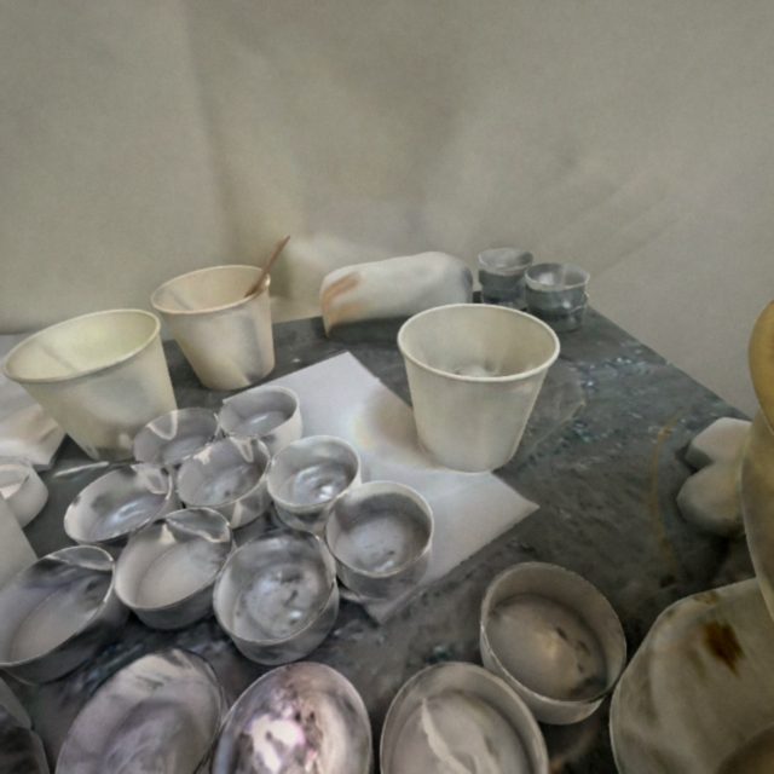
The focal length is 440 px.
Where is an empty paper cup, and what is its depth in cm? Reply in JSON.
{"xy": [78, 374], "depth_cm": 19.2}
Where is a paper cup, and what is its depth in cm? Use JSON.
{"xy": [242, 352], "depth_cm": 26.5}
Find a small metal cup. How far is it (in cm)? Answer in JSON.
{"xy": [44, 624], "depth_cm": 16.2}
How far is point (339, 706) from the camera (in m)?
0.134
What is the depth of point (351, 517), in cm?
18.7
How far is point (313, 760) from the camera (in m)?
0.124
